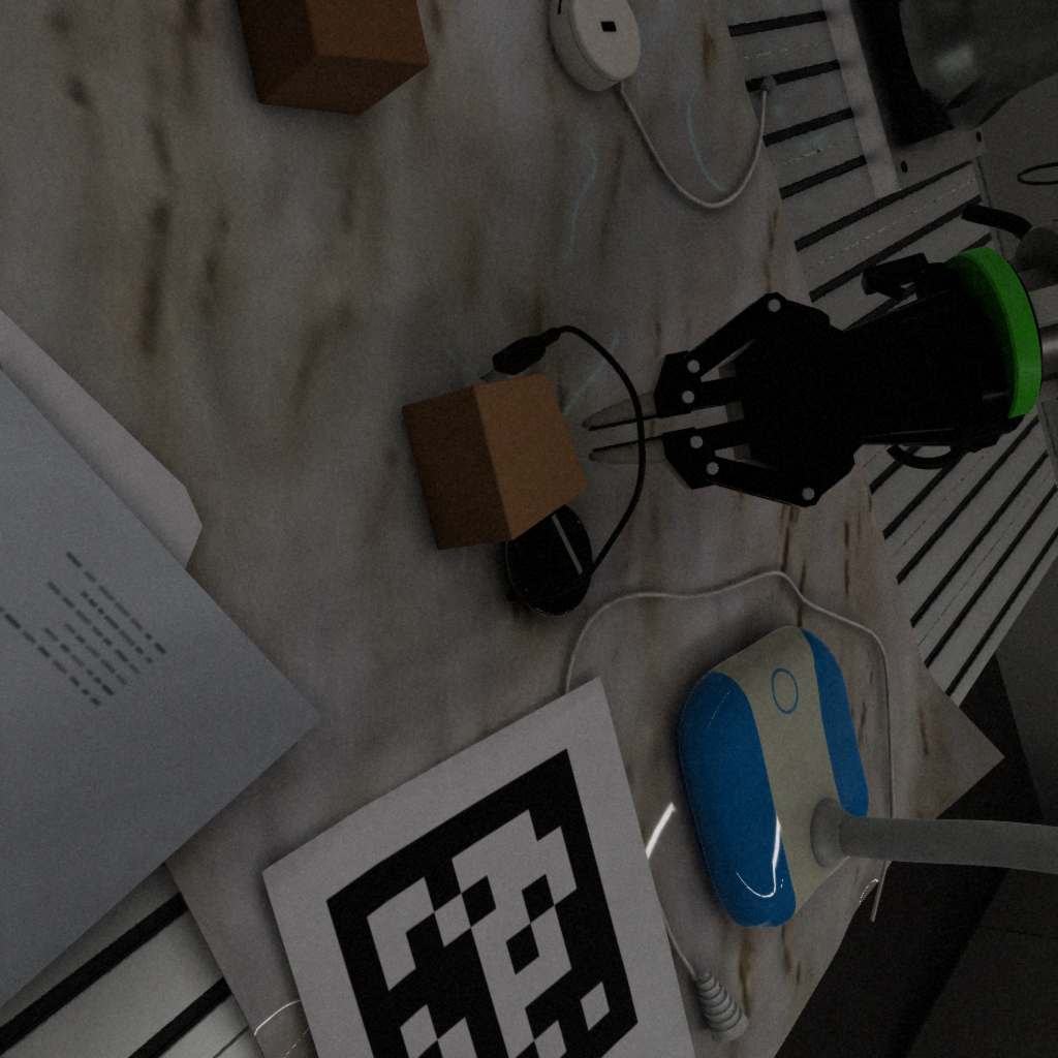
estimated width of the light-brown block near (508, 455) - 7.5 cm
closer one (the white round docking station near (600, 31), the light-brown block near (508, 455)) - the light-brown block
